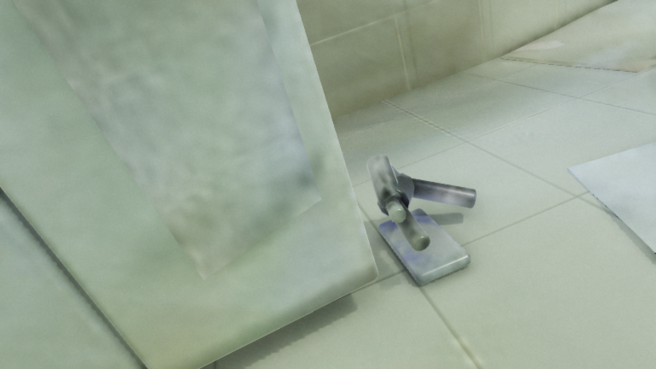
Distance of the spot at pixel (499, 121) from the lens? Give it in cm. No need to be exact.
33 cm
The spot at pixel (357, 18) and the small grey fastener at pixel (414, 234): which is further from the camera?
the spot at pixel (357, 18)
I'd like to know the distance between the spot at pixel (366, 148) and the small grey fastener at pixel (414, 234). Give it in cm. No need to be exact.
19 cm
Camera distance of the spot at pixel (366, 148)? Give it in cm. No need to be exact.
36 cm
Less than 20 cm between the lens and the spot at pixel (148, 122)? (Y/N)
Y
Which object lies further away from the lens, the spot at pixel (61, 33) or the spot at pixel (423, 268)?
the spot at pixel (423, 268)
